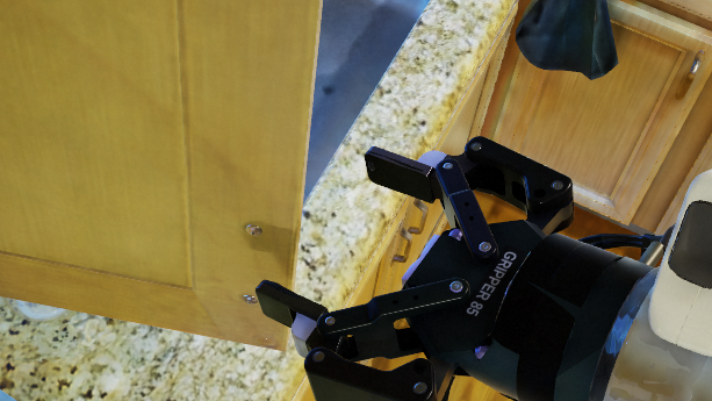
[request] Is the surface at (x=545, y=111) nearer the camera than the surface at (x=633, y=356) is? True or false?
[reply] False
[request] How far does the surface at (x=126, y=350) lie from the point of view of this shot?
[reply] 1252 mm
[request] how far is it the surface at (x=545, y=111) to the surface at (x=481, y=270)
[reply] 1712 mm
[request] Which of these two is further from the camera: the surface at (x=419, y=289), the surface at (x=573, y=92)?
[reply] The surface at (x=573, y=92)
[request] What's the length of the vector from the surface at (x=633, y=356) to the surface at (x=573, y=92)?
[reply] 1716 mm
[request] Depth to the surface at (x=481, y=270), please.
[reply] 520 mm
